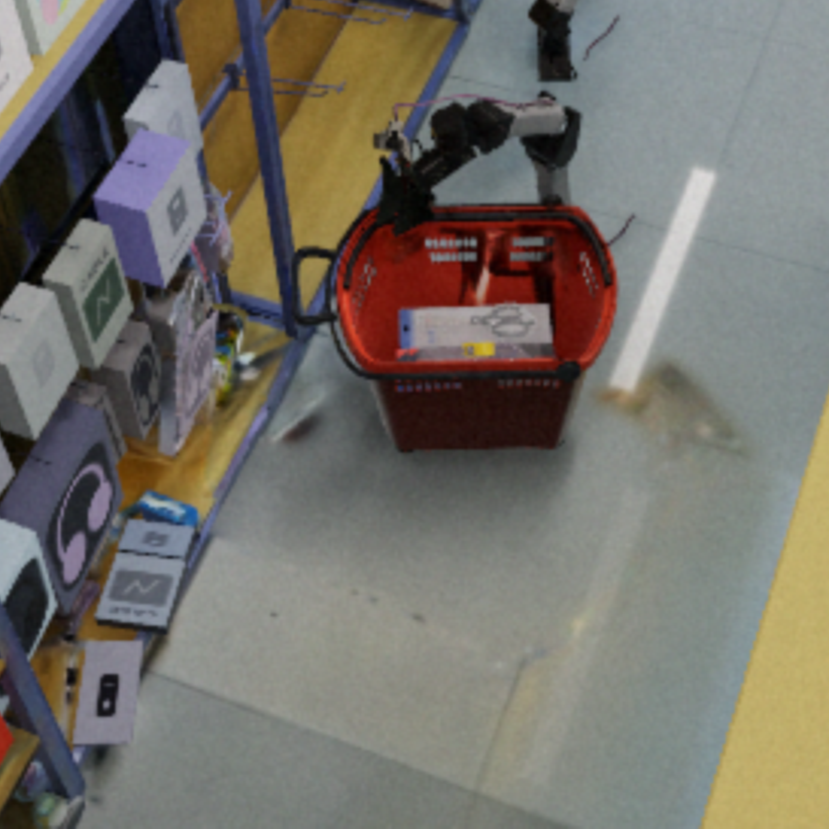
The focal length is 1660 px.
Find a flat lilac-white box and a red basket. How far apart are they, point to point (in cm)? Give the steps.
Flat lilac-white box: pixel (101, 696), depth: about 285.3 cm
Red basket: pixel (450, 420), depth: about 304.8 cm
Offset across the image: about 76.6 cm
Depth offset = 304.8 - 285.3 = 19.5 cm
Straight-line distance = sqrt(offset across the image^2 + depth offset^2) = sqrt(76.6^2 + 19.5^2) = 79.0 cm
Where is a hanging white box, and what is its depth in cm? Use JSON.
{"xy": [13, 365], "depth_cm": 240.1}
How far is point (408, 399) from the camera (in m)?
2.99
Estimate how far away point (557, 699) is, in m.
2.85
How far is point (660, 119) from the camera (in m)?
3.71
